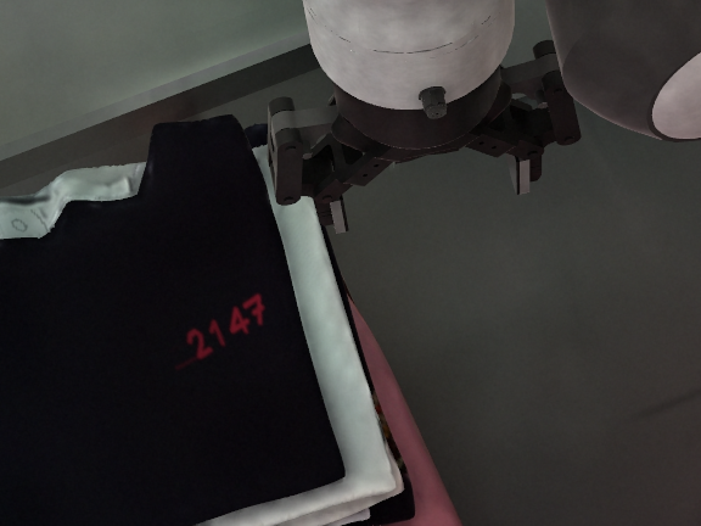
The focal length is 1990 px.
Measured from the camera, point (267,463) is 1.13 m away.
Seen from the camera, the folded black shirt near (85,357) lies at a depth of 1.16 m.
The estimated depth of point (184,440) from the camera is 1.14 m.
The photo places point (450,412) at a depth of 1.88 m.
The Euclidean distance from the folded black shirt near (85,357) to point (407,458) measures 0.23 m.
